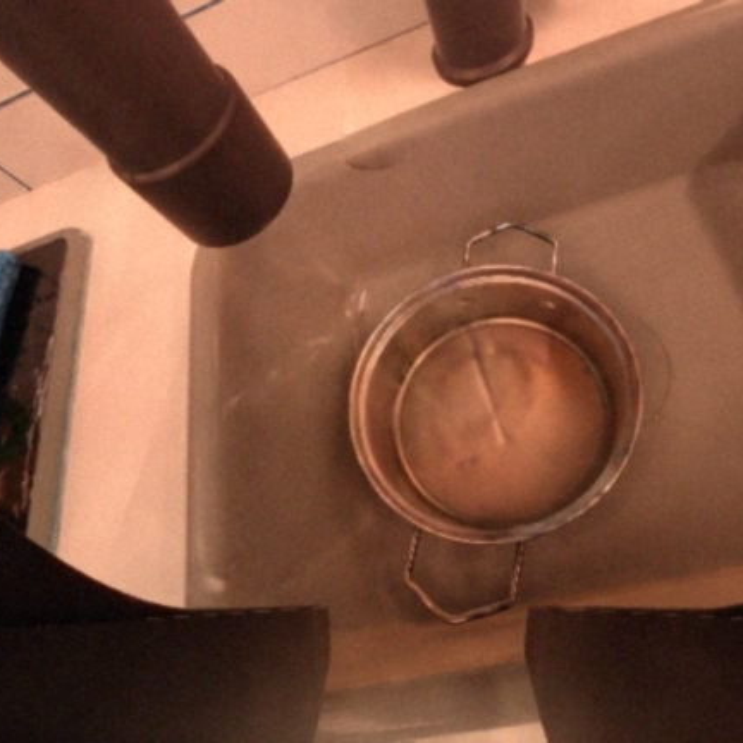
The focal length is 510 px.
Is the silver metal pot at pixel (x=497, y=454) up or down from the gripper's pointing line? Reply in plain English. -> It's down.
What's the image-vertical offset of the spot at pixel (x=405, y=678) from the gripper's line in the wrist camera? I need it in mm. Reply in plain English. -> A correction of 23 millimetres down.
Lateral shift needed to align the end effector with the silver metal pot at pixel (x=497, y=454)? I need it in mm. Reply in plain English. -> From here, 29 millimetres to the right.
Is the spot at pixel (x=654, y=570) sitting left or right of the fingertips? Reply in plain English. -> Right, as far as I can tell.
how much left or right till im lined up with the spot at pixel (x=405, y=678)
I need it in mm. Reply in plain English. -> I'd say 5 millimetres to the left.
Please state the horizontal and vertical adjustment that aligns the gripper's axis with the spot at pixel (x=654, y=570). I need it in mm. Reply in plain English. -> The gripper should go 76 millimetres to the right and 35 millimetres down.
